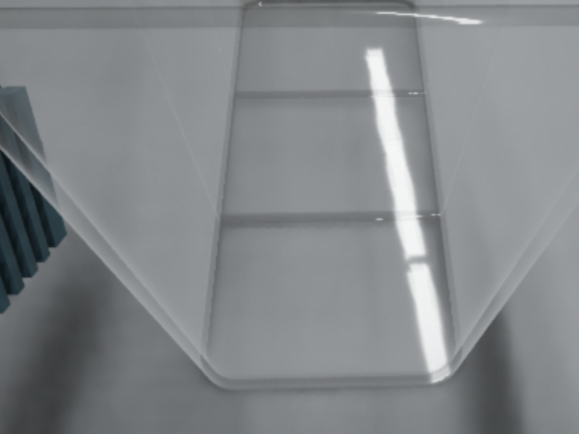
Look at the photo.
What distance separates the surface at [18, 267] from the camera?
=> 0.083 metres
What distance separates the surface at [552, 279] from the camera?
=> 0.129 metres
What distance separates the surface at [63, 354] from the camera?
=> 0.132 metres
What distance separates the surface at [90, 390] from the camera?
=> 0.127 metres
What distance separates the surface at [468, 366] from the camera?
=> 0.121 metres
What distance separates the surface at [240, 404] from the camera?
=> 0.122 metres
